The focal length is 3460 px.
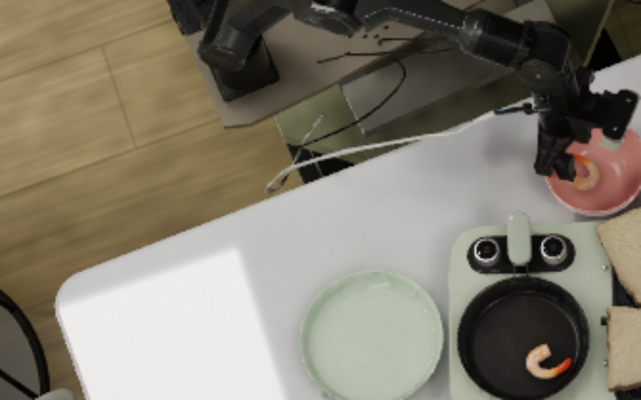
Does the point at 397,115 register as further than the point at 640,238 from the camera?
Yes

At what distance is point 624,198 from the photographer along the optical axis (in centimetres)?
437.7

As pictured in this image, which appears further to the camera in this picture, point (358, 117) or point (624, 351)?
point (358, 117)

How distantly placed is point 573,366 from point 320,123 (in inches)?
32.02

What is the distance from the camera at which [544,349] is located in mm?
4265

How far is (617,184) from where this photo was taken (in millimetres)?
4395

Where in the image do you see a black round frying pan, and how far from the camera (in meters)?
[529, 309], 4.301 meters

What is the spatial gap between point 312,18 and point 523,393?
1.759ft

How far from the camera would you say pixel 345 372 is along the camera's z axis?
4.349m

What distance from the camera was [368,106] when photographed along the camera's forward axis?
4.927 metres

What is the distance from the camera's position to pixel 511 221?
169.07 inches

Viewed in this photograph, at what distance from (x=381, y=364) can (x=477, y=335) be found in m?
0.134

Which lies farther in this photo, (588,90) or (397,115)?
(397,115)

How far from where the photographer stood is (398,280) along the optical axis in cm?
437.4

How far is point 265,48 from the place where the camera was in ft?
14.669

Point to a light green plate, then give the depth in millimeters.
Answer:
(354, 324), 4371 millimeters

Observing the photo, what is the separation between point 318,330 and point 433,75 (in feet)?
2.212

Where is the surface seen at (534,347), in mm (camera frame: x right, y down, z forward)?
(265, 182, 4282)

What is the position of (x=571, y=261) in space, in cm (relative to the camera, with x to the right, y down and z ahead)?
(31.2, 7.6, 430.9)
